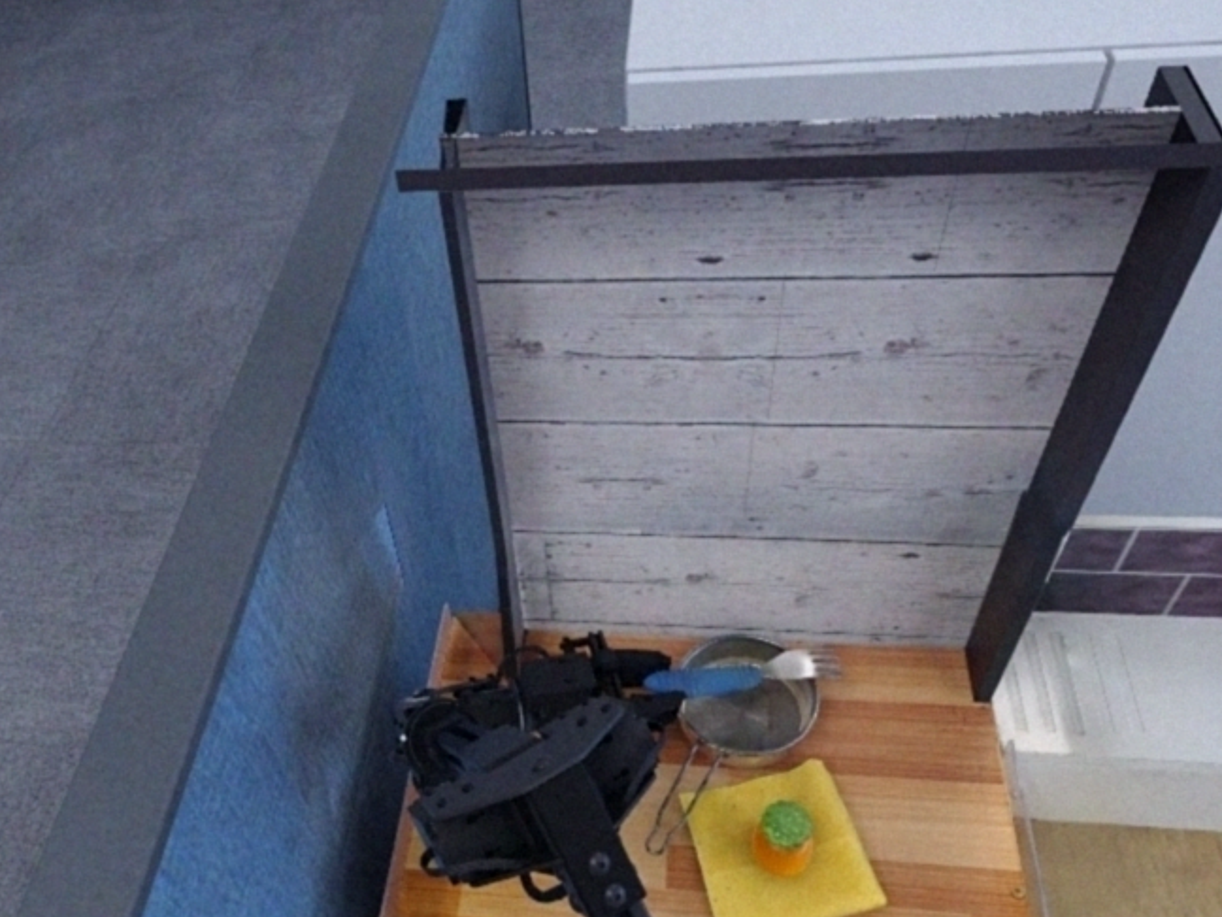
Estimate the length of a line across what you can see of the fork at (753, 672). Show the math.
Real size ~ 12.2 cm
Opposite edges: (649, 688), (820, 662)
Size in pixels = sqrt((820 - 649)**2 + (688 - 662)**2) = 173 px
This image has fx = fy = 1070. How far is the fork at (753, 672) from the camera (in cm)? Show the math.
Depth = focal length * real size / size in pixels = 1070 * 12.2 / 173 = 75.5 cm
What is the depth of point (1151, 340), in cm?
50.9
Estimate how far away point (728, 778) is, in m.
0.748
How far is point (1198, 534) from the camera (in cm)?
72.0
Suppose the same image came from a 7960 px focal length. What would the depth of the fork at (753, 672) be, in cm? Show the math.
Depth = focal length * real size / size in pixels = 7960 * 12.2 / 173 = 561.3 cm
